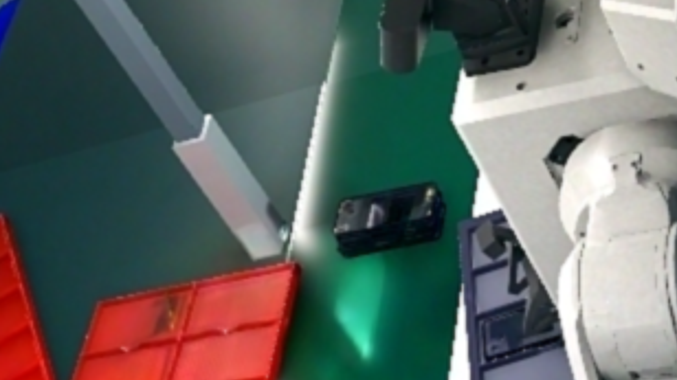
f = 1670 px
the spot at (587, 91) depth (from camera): 132 cm
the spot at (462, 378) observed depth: 218 cm
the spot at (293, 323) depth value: 241 cm
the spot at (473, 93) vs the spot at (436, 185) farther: The spot at (436, 185)
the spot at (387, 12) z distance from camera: 133 cm
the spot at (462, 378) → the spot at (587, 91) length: 93 cm
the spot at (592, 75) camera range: 132 cm
